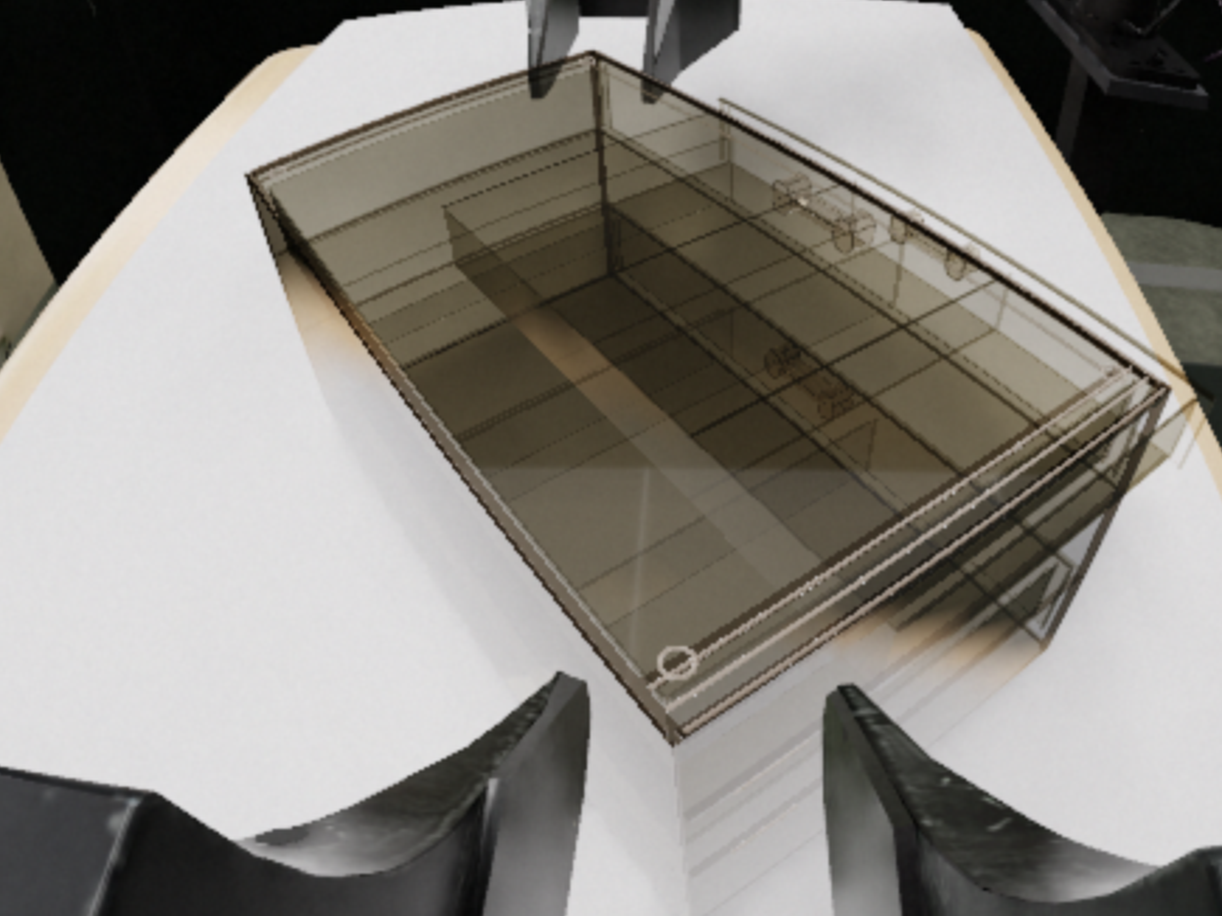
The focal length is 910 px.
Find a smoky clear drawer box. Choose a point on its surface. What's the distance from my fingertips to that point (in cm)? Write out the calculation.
Where the fingertips would meet: pixel (701, 676), depth ≈ 14.3 cm
Smoky clear drawer box: pixel (917, 473), depth ≈ 16.3 cm
Forward = object depth − fingertip depth = 16.3 − 14.3 = 2.0 cm
Right of the fingertips ≈ 3.9 cm
Down from the fingertips ≈ -3.3 cm
Total distance = √(forward² + right² + down²) = √(2.0² + 3.9² + (-3.3)²) = 5.5 cm
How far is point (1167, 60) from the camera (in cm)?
53.6
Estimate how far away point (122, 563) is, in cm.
28.3
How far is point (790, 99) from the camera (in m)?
0.503
